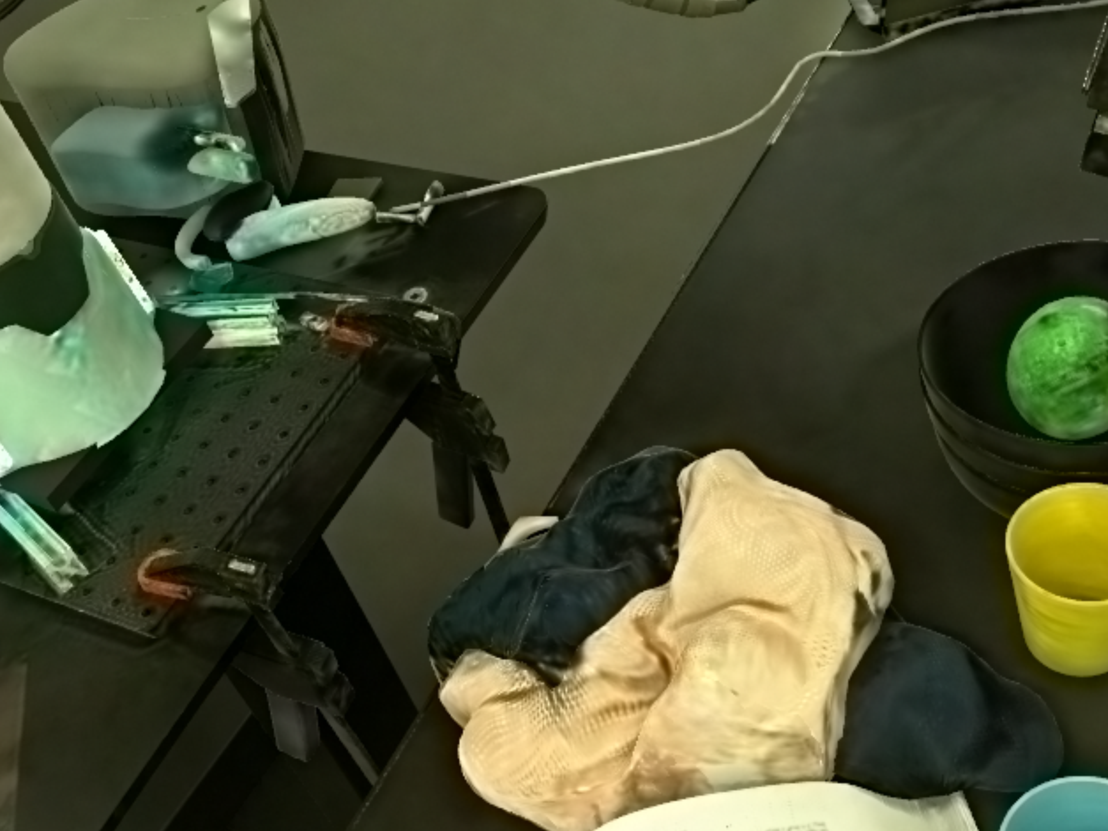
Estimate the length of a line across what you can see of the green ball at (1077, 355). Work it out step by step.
Actual size ≈ 7.7 cm
Opposite edges: (1077, 297), (1077, 439)
Size in pixels = 439 - 297 = 142 px
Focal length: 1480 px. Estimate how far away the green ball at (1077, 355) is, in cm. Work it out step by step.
Depth = focal length · actual size / size in pixels = 1480 · 7.7 / 142 = 80.3 cm
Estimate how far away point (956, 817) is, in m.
0.740
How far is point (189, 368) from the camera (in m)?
1.040
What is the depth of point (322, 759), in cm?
124.4
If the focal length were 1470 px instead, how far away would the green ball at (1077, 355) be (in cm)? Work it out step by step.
Depth = focal length · actual size / size in pixels = 1470 · 7.7 / 142 = 79.7 cm
